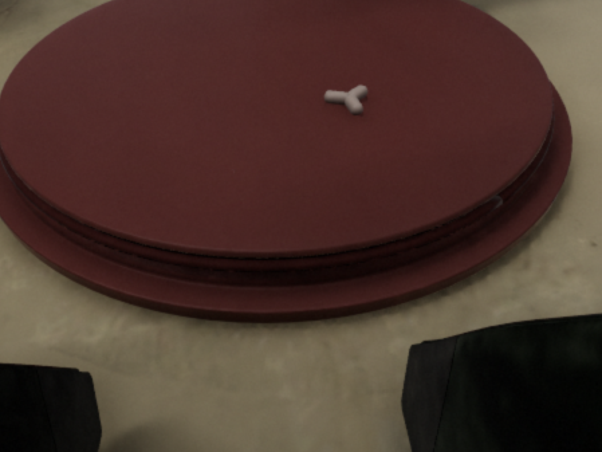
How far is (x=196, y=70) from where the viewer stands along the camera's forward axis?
0.457 feet

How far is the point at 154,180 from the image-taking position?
0.108 metres

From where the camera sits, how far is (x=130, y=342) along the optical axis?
96mm

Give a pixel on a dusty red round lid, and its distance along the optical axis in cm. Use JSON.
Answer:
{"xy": [343, 172], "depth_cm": 11.0}

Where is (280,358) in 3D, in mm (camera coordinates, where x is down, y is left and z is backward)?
(22, 4, -94)

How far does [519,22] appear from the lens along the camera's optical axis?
0.186 metres

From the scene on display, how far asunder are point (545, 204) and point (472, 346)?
6.9cm

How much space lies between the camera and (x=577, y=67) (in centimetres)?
16.5

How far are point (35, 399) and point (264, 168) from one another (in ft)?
0.213

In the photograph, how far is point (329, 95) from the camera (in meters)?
0.126

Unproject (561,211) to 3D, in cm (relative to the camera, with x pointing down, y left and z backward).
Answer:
(-0.3, -5.2, -12.1)

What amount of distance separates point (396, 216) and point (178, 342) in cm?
4.3

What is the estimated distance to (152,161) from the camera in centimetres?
11.2

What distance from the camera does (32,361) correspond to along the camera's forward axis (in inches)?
3.65
